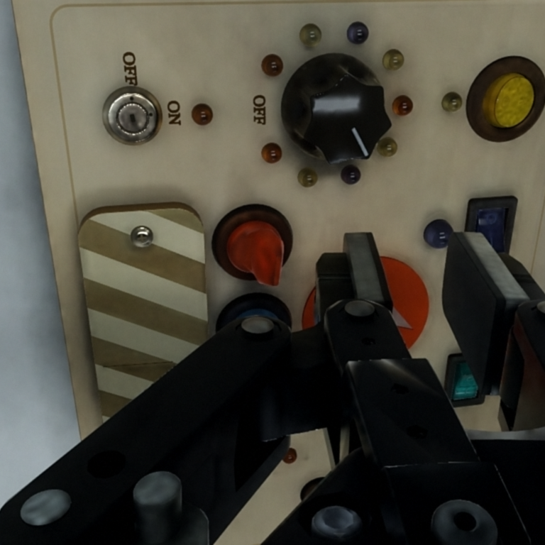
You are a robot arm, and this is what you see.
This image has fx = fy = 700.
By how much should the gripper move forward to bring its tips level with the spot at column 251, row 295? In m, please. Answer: 0.027 m.
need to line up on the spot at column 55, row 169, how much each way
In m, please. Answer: Left: 0.087 m and up: 0.020 m.
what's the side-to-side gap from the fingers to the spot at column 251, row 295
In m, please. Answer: Left: 0.039 m.
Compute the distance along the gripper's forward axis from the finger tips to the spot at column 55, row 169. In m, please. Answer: 0.018 m.
